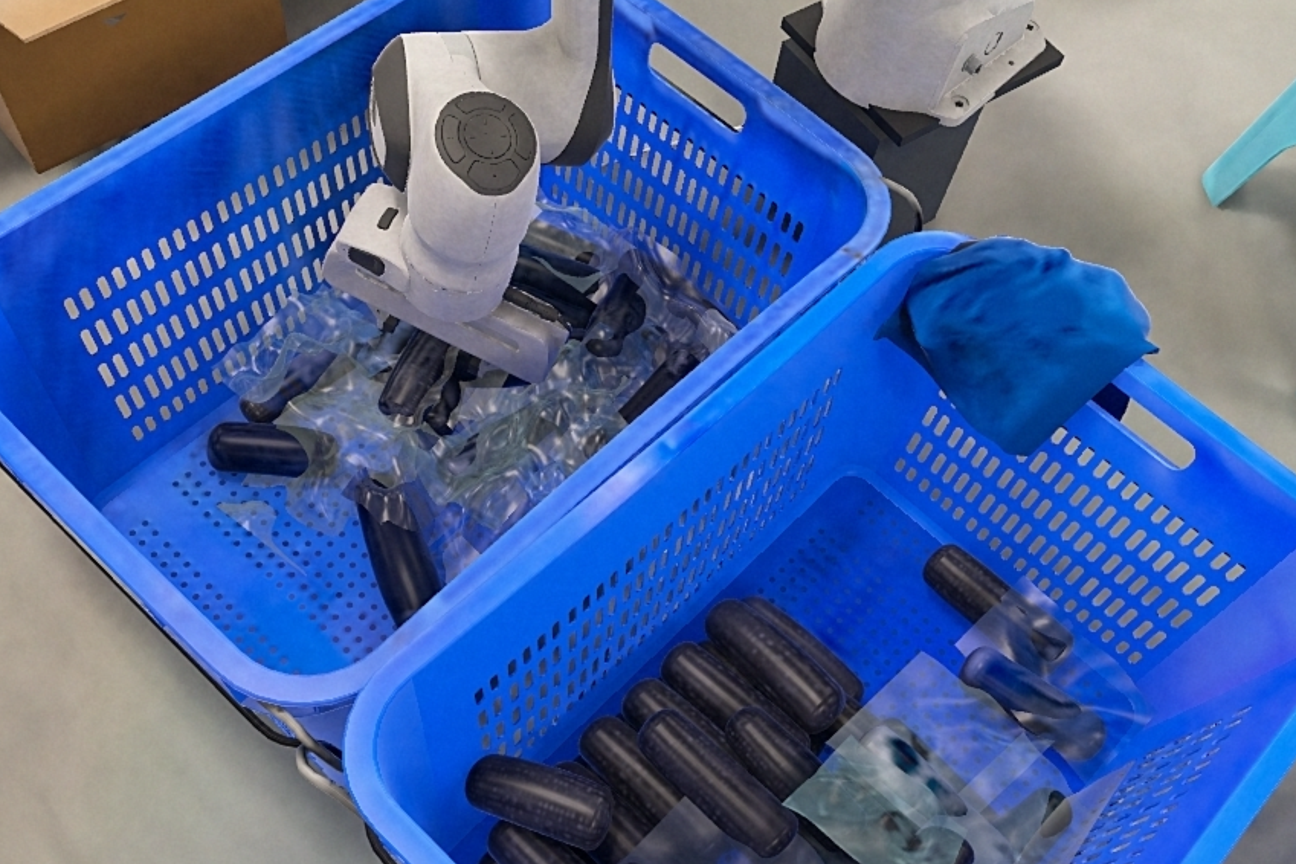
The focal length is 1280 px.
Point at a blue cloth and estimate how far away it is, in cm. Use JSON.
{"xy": [1067, 339], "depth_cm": 88.3}
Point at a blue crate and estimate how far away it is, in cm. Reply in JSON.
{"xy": [280, 669], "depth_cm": 102.9}
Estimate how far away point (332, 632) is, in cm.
104.8
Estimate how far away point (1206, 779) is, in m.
0.824
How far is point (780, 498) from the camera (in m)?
1.078
